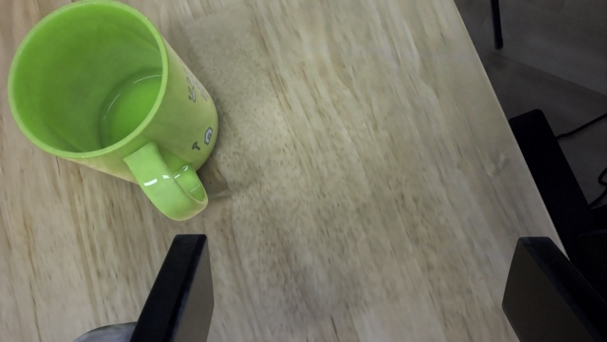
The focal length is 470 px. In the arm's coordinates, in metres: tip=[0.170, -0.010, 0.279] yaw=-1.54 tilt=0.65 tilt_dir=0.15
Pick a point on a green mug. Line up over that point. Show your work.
Green mug: at (74, 71)
Spot straight below the gripper: (352, 257)
Offset right in the image ≈ -0.165 m
Offset up in the image ≈ 0.110 m
Image right, in the arm's axes = (cos(yaw), sin(yaw)) = (cos(-1.54), sin(-1.54)) = (0.031, -1.000)
Image up, in the arm's axes = (-sin(yaw), cos(yaw)) = (1.000, 0.031)
Move = offset right × image right + offset up × image up = -0.165 × (0.031, -1.000) + 0.110 × (1.000, 0.031) = (0.105, 0.168) m
Goal = tip + move = (0.170, -0.010) + (0.105, 0.168) = (0.275, 0.158) m
Distance to move = √(0.105² + 0.168²) = 0.198 m
Already lined up (within 0.02 m)? 0.198 ≥ 0.02, so no
